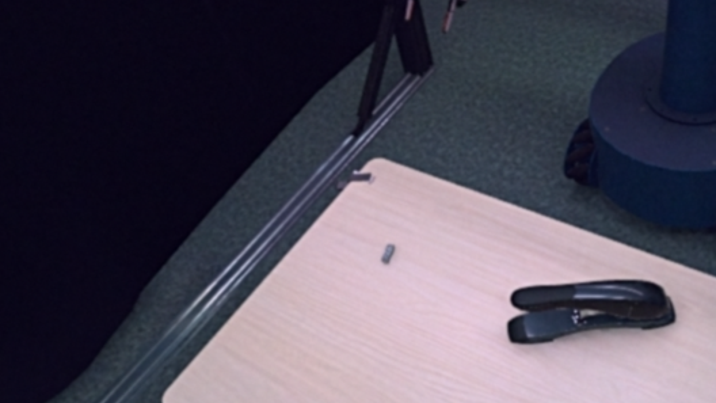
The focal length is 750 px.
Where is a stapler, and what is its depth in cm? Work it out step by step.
Position in the image: (643, 312)
Edges: (515, 316), (671, 299)
Apparent size = sqrt((671 - 515)^2 + (316 - 299)^2) = 157 px
Actual size ≈ 22.7 cm
Distance = focal length * actual size / apparent size = 750 * 22.7 / 157 = 108.4 cm
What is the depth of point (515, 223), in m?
1.284
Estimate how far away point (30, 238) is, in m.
1.878
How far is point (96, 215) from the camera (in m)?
2.048
